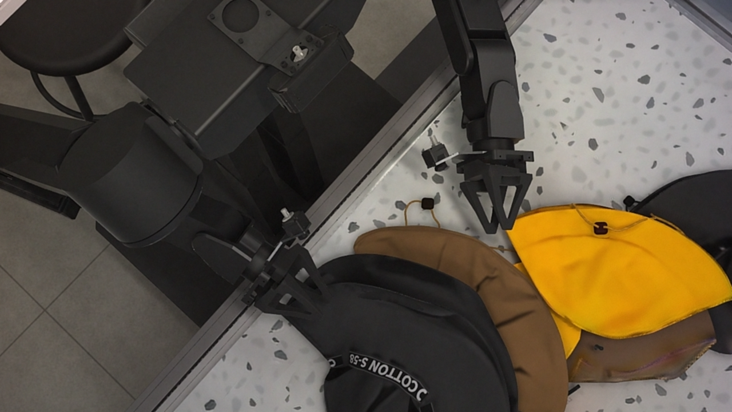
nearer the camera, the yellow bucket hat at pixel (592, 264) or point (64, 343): yellow bucket hat at pixel (592, 264)
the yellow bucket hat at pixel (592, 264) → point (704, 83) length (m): 0.4
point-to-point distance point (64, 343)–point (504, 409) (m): 1.2
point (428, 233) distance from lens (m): 1.5
